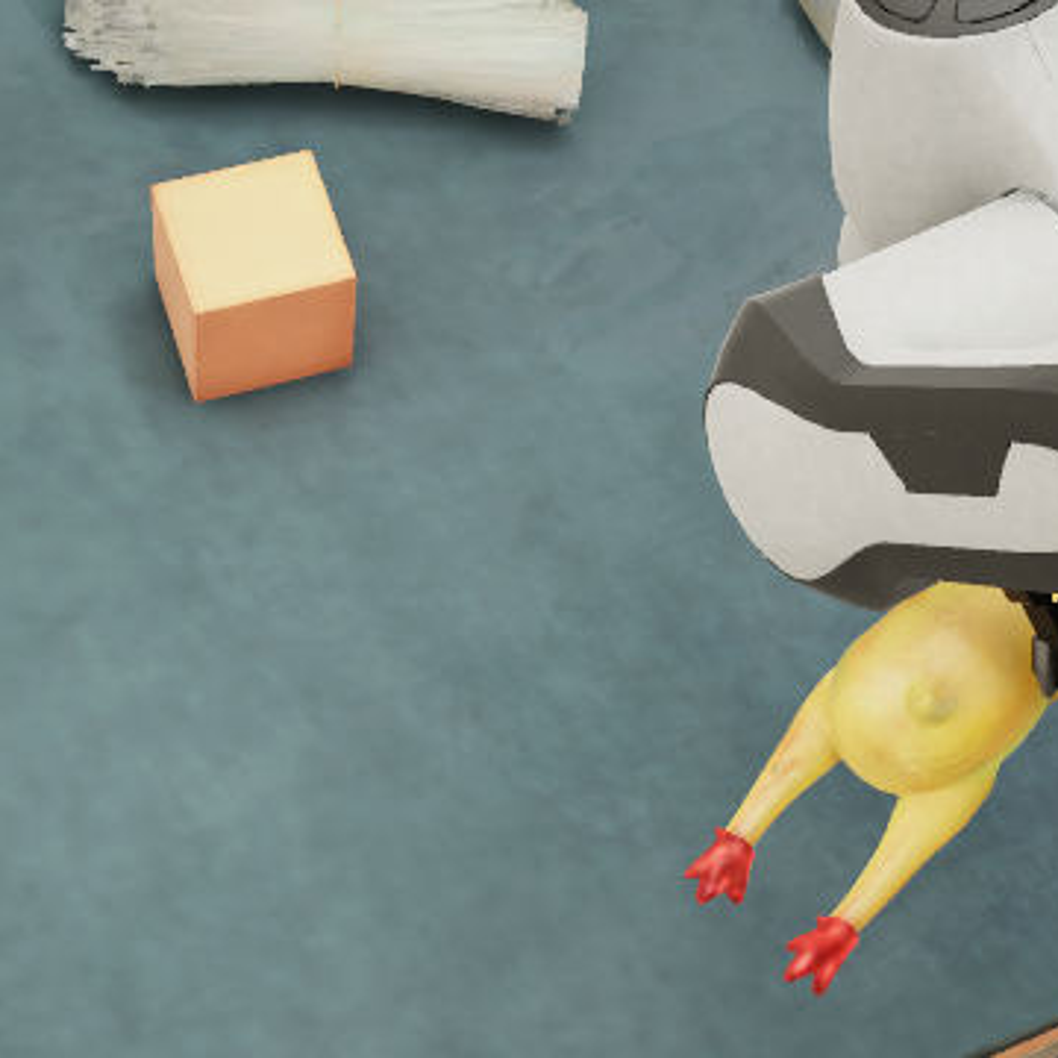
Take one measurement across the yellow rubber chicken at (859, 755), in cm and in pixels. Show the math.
True span ≈ 7.3 cm
Edges: (802, 707), (952, 834)
Span in pixels = √((952 - 802)² + (834 - 707)²) = 197 px
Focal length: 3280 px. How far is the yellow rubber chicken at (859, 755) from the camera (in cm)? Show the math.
Depth = focal length × true span / span in pixels = 3280 × 7.3 / 197 = 121.5 cm
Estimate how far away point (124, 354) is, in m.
1.450
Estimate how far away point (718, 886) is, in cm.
121.7
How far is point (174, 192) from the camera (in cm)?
141.2
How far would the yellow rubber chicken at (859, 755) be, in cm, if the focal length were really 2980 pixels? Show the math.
Depth = focal length × true span / span in pixels = 2980 × 7.3 / 197 = 110.4 cm
